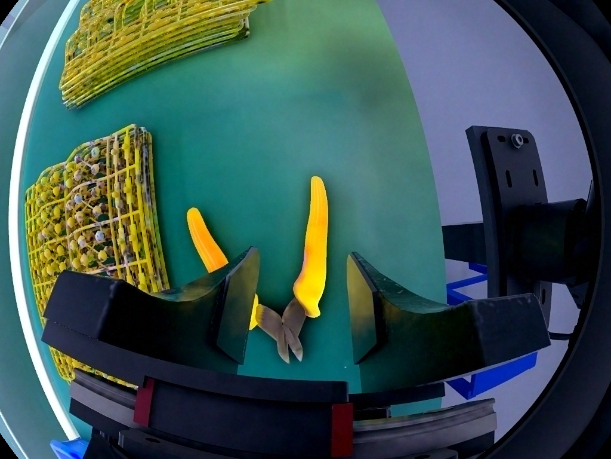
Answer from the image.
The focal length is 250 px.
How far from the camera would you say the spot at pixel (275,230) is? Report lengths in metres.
0.18

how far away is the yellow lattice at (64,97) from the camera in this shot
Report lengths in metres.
0.16

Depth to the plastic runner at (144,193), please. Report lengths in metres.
0.17

